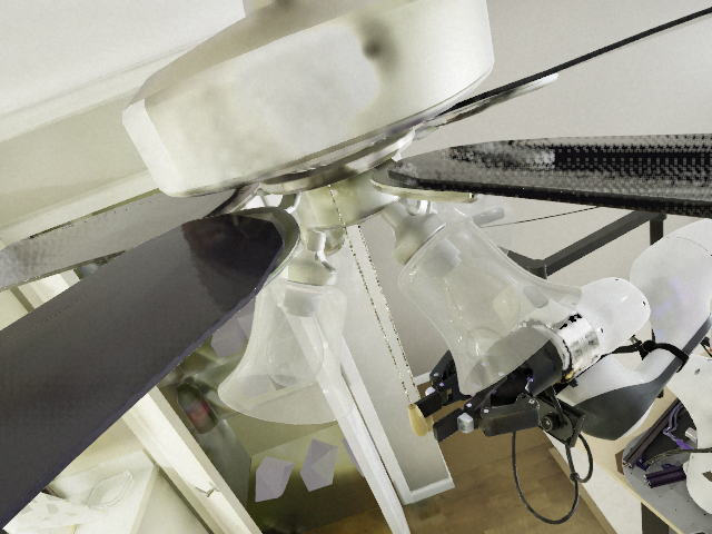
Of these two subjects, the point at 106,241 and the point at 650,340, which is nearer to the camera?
the point at 106,241

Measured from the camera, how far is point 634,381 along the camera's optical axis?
1.833 feet

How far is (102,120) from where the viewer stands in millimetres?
1408

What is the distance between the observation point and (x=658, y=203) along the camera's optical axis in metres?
0.128

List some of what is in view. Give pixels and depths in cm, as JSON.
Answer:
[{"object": "ceiling fan", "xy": [57, 385], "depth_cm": 20.5}]

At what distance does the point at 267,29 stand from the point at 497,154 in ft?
0.472

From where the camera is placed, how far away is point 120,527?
1.743 metres

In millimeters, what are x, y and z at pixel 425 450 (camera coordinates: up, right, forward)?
(-965, 367, 2241)

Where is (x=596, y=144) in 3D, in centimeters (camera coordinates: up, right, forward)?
(6.7, 13.1, 23.0)

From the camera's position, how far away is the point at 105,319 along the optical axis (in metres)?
0.242

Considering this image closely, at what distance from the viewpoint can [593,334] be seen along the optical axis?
49.9 cm

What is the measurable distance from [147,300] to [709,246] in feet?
2.485

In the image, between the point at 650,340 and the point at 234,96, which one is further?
the point at 650,340

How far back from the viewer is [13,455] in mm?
175

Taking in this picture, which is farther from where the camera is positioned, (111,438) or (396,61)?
(111,438)

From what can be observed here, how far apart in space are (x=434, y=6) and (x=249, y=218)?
180mm

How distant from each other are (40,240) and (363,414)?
5.583 feet

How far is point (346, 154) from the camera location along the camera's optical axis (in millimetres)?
340
